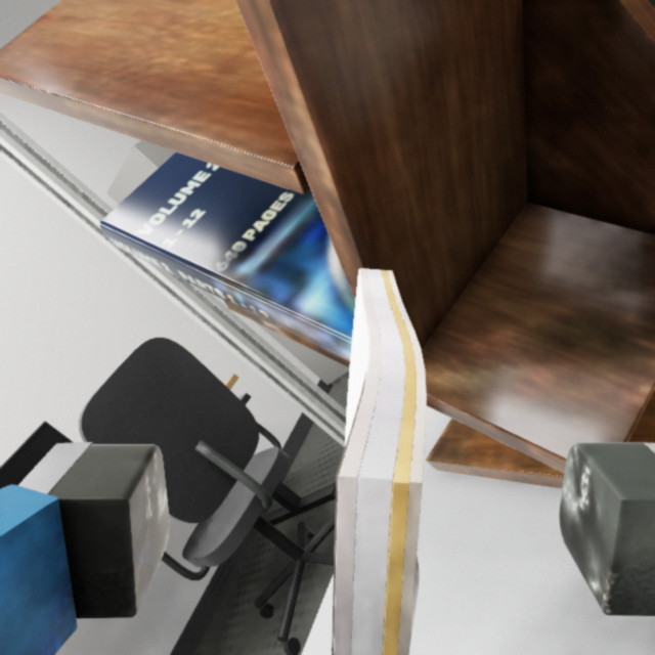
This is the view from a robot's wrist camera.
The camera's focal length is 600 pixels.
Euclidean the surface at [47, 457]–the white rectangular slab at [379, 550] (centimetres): 5
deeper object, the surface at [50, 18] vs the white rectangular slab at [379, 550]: surface at [50, 18]
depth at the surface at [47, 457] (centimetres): 8
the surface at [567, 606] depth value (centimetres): 27
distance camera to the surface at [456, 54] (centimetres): 24
